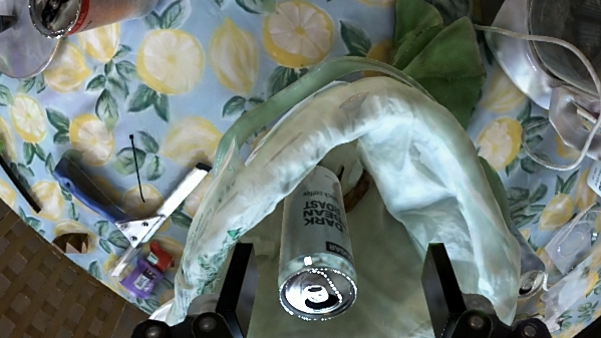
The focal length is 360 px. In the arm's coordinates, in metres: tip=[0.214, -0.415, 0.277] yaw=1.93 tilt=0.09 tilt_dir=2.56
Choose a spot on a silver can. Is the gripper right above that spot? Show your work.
Silver can: pixel (328, 267)
Spot straight below the gripper: (321, 107)
Error right in the picture ≈ -0.004 m
Error up in the picture ≈ -0.058 m
Picture right, in the arm's axes = (cos(yaw), sin(yaw)) = (cos(1.93), sin(1.93)) = (-0.352, 0.936)
Picture up, in the arm's axes = (-sin(yaw), cos(yaw)) = (-0.936, -0.352)
Move = error right × picture right + error up × picture up = -0.004 × (-0.352, 0.936) + (-0.058) × (-0.936, -0.352) = (0.056, 0.017) m
Target = tip + move = (0.214, -0.415) + (0.056, 0.017) = (0.270, -0.398) m
Length of the move = √(0.056² + 0.017²) = 0.059 m
Lined up (within 0.02 m)? 0.059 ≥ 0.02, so no
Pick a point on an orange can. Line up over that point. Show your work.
Orange can: pixel (56, 4)
Spot straight below the gripper: (321, 107)
Error right in the picture ≈ -0.200 m
Error up in the picture ≈ 0.123 m
Picture right, in the arm's axes = (cos(yaw), sin(yaw)) = (cos(1.93), sin(1.93)) = (-0.352, 0.936)
Picture up, in the arm's axes = (-sin(yaw), cos(yaw)) = (-0.936, -0.352)
Move = error right × picture right + error up × picture up = -0.200 × (-0.352, 0.936) + 0.123 × (-0.936, -0.352) = (-0.045, -0.230) m
Target = tip + move = (0.214, -0.415) + (-0.045, -0.230) = (0.169, -0.645) m
Length of the move = √((-0.045)² + (-0.230)²) = 0.234 m
Lined up to begin with (within 0.02 m)? 0.234 ≥ 0.02, so no
